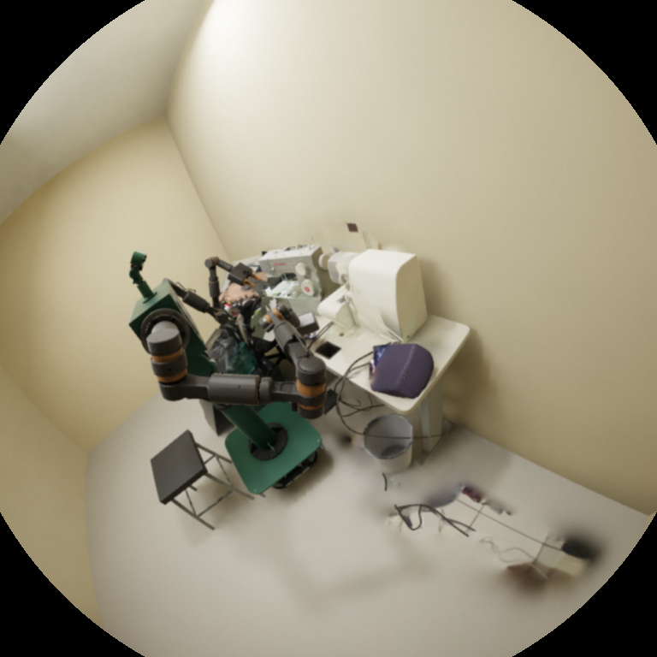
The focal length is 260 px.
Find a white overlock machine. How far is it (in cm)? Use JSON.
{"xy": [391, 291], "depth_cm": 77.8}
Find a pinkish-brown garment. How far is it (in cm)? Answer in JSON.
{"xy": [233, 292], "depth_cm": 164.4}
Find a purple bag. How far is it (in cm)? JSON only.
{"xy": [393, 366], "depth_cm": 76.0}
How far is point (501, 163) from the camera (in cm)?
44.5
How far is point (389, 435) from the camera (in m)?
1.283
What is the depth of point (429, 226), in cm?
74.3
